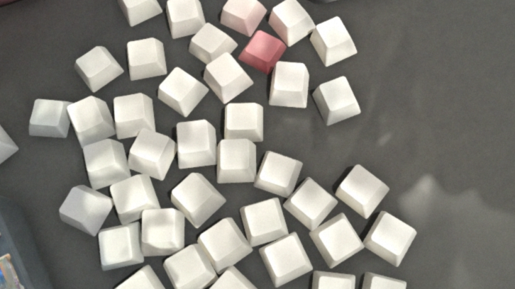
Prompt: Where along the depth axis is the keycap near (x=286, y=253), counting from the camera?
Response: The keycap near (x=286, y=253) sits about 0.243 m away.

Prompt: To grasp the keycap near (x=286, y=253), what opening width is needed?
Response: I'd put it at 0.018 m.

